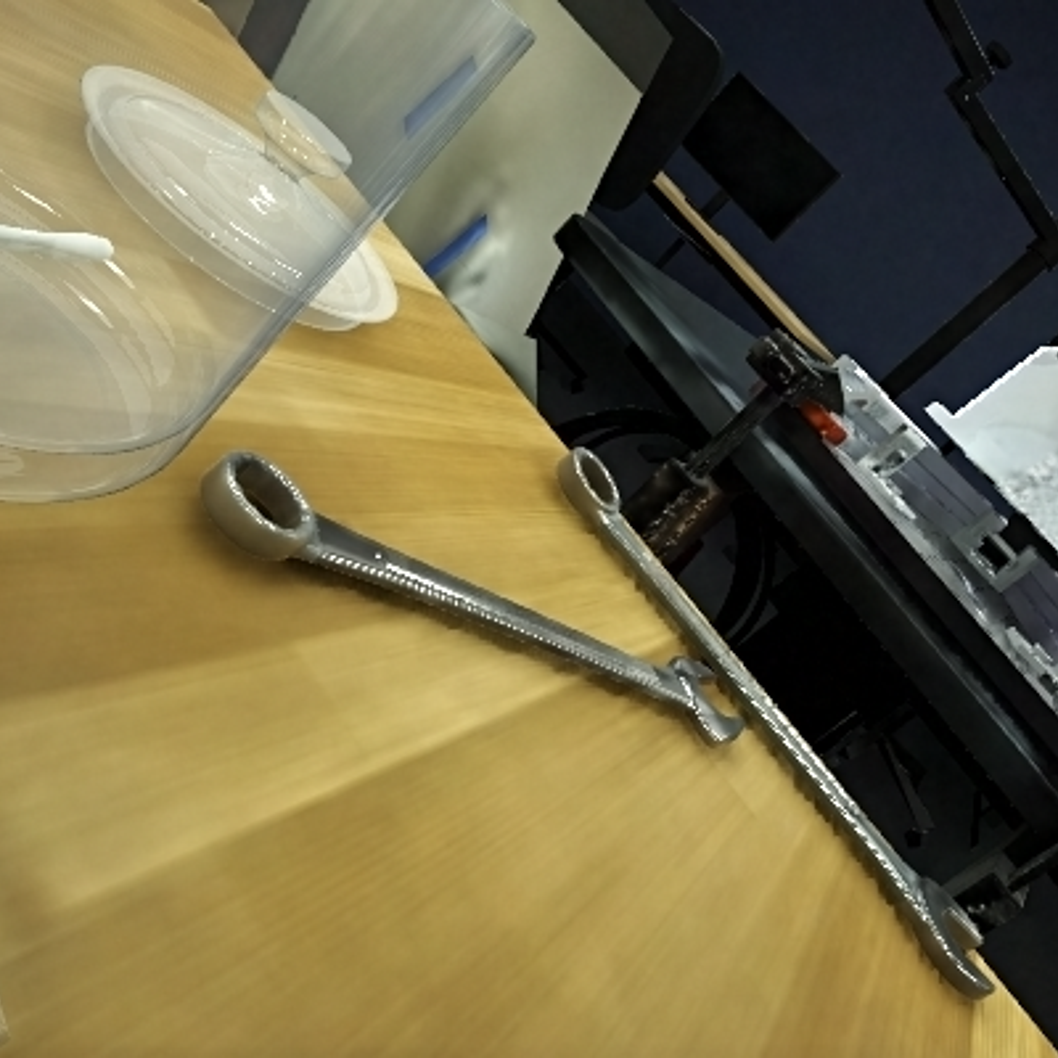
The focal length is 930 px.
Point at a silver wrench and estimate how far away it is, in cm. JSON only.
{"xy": [916, 900], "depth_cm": 26.9}
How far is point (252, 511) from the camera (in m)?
0.158
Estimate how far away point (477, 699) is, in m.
0.187
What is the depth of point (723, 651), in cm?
29.5
